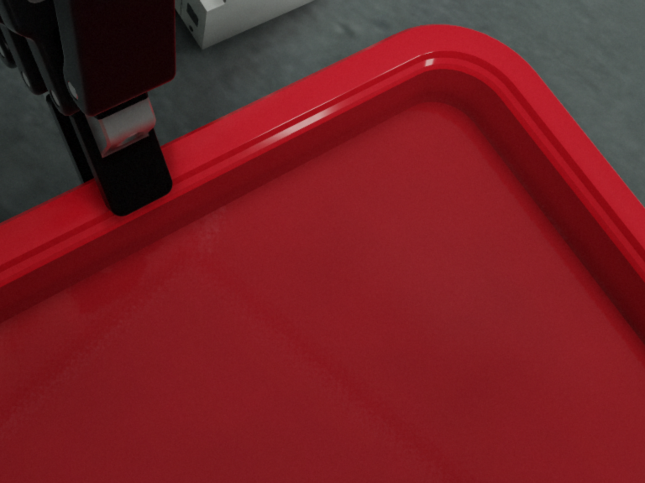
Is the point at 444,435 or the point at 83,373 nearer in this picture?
the point at 83,373

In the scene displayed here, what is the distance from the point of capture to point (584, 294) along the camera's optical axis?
1.070 feet

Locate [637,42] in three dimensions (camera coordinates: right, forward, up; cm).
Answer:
(15.5, 42.9, 9.8)

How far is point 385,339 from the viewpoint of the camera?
0.985 ft

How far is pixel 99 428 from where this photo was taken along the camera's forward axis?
26.6 centimetres

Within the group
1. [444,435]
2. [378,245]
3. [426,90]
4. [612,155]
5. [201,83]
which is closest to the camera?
[444,435]

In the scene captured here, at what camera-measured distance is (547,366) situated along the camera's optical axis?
0.311 metres

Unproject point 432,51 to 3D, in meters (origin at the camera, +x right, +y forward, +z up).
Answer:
(0.041, 0.325, 0.071)

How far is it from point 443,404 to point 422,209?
73 mm

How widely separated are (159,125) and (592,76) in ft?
0.680

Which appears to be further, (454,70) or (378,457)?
(454,70)

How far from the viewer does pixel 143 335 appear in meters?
0.281

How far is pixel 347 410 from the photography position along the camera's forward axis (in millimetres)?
287

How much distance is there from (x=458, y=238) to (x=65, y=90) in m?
0.155

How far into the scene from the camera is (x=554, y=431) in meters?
0.302

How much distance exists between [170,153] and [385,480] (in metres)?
0.128

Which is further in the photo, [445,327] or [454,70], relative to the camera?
[454,70]

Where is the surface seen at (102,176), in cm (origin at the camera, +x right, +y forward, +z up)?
(-6.7, 26.0, 2.0)

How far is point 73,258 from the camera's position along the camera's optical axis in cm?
27.4

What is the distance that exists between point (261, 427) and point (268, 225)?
7.2 cm

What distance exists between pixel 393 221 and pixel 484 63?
0.234 feet

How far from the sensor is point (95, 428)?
10.48 inches

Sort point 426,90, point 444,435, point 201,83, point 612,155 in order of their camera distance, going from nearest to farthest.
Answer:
point 444,435 < point 426,90 < point 201,83 < point 612,155
